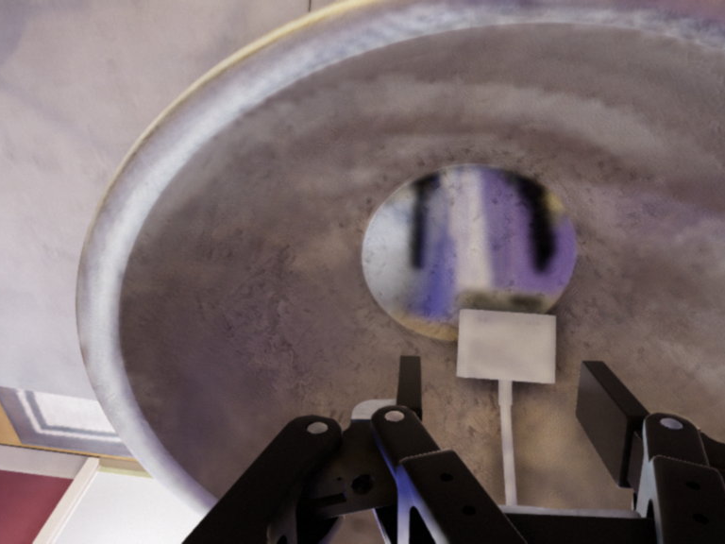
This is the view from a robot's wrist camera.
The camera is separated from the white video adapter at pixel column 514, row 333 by 17.7cm.
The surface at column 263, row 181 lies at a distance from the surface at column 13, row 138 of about 10.0cm.
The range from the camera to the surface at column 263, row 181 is 13.6cm.
